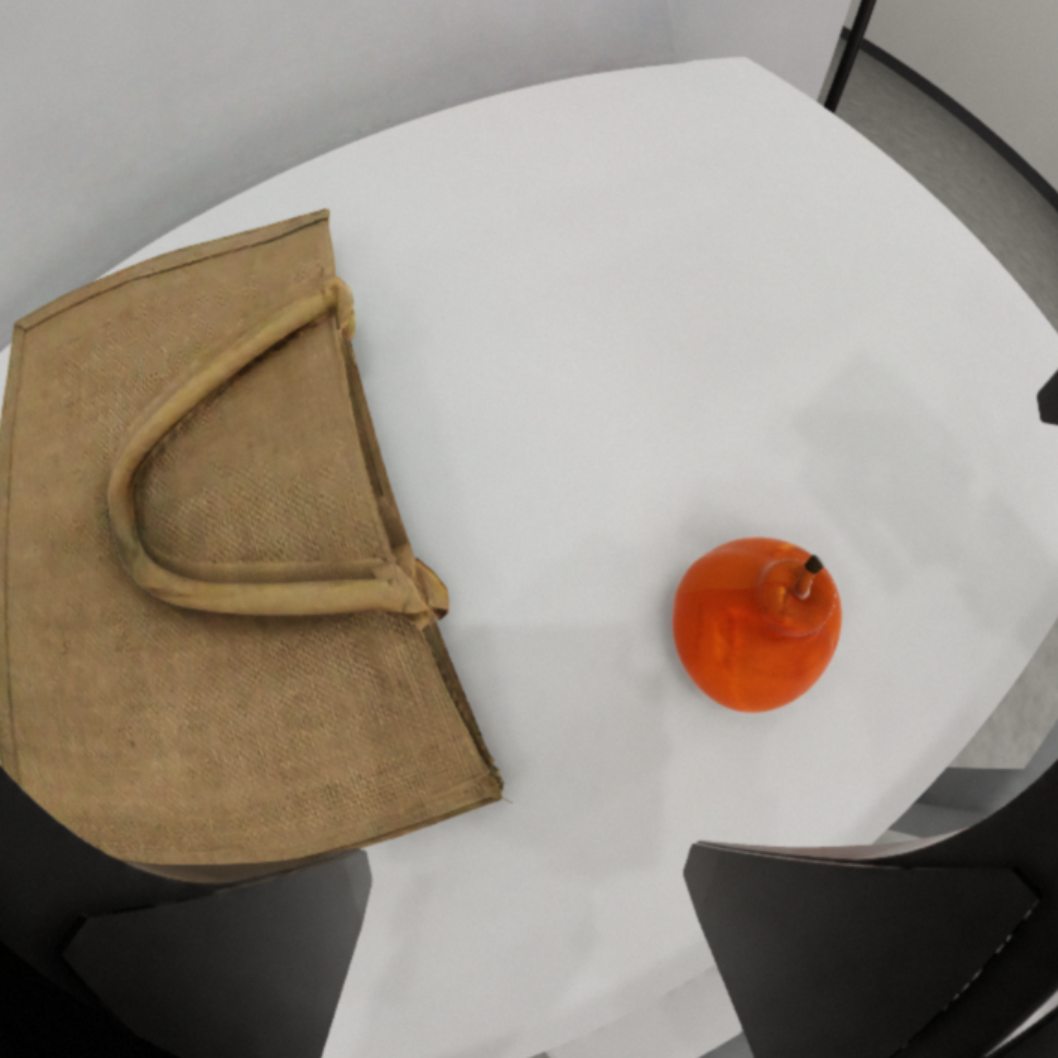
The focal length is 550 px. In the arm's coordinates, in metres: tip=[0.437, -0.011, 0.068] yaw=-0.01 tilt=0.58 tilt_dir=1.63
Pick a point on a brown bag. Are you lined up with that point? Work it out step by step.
Brown bag: pixel (227, 621)
Going straight down, the gripper lands at: (527, 782)
Offset right in the picture ≈ -0.139 m
Offset up in the picture ≈ 0.070 m
Picture right, in the arm's axes = (cos(yaw), sin(yaw)) = (cos(-0.01), sin(-0.01)) = (1.000, -0.010)
Picture up, in the arm's axes = (-sin(yaw), cos(yaw)) = (0.010, 1.000)
Move = offset right × picture right + offset up × picture up = -0.139 × (1.000, -0.010) + 0.070 × (0.010, 1.000) = (-0.138, 0.071) m
New position = tip + move = (0.437, -0.011) + (-0.138, 0.071) = (0.299, 0.060) m
Length of the move = √((-0.138)² + 0.071²) = 0.155 m
Lined up (within 0.02 m)? 0.155 ≥ 0.02, so no
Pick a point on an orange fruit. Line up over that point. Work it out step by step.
Orange fruit: pixel (772, 648)
Going straight down, the gripper lands at: (527, 782)
Offset right in the picture ≈ 0.098 m
Offset up in the picture ≈ 0.055 m
Picture right, in the arm's axes = (cos(yaw), sin(yaw)) = (cos(-0.01), sin(-0.01)) = (1.000, -0.010)
Picture up, in the arm's axes = (-sin(yaw), cos(yaw)) = (0.010, 1.000)
Move = offset right × picture right + offset up × picture up = 0.098 × (1.000, -0.010) + 0.055 × (0.010, 1.000) = (0.099, 0.054) m
New position = tip + move = (0.437, -0.011) + (0.099, 0.054) = (0.536, 0.043) m
Length of the move = √(0.099² + 0.054²) = 0.113 m
Lined up already (within 0.02 m)? 0.113 ≥ 0.02, so no
